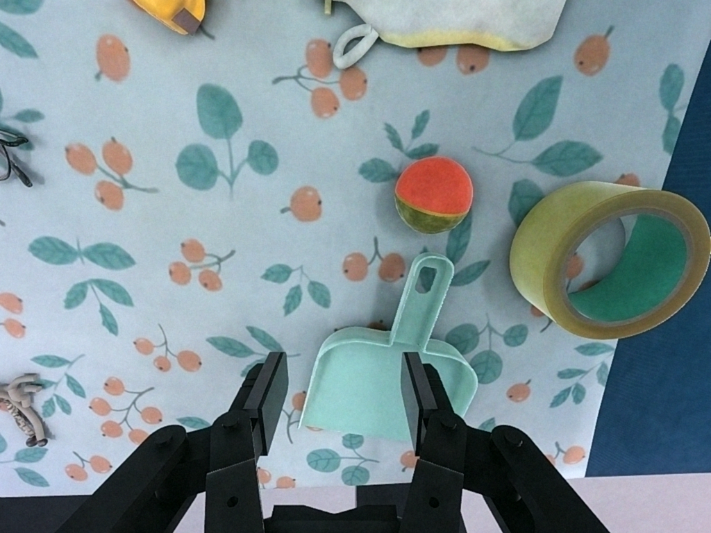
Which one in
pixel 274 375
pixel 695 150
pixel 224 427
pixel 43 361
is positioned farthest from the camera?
pixel 43 361

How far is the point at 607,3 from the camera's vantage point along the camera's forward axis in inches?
7.53

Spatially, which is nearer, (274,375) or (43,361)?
(274,375)

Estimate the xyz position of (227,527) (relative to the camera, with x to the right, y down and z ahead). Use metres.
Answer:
(-0.028, 0.057, 0.069)

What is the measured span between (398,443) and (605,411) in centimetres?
19.7

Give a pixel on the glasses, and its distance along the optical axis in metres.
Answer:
(6, 168), 0.215 metres

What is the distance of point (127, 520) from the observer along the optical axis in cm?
7.7

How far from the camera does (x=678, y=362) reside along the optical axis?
277 millimetres

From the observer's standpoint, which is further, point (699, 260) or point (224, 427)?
point (699, 260)

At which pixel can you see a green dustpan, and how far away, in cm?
[361,374], 27.7 cm

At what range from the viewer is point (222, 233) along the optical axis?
0.238 meters

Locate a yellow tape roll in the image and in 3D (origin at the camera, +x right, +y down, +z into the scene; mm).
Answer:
[673, 225], at (192, -25, 189)

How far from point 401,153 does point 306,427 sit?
0.849ft

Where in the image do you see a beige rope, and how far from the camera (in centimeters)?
(13, 402), 28.3 centimeters

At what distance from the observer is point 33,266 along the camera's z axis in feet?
0.810

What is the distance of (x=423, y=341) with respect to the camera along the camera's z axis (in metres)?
0.233

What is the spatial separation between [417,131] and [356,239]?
0.087m

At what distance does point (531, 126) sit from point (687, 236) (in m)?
0.115

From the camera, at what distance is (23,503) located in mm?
420

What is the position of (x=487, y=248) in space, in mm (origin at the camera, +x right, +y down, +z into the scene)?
(101, -14, 242)

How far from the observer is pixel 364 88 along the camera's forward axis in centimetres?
20.6
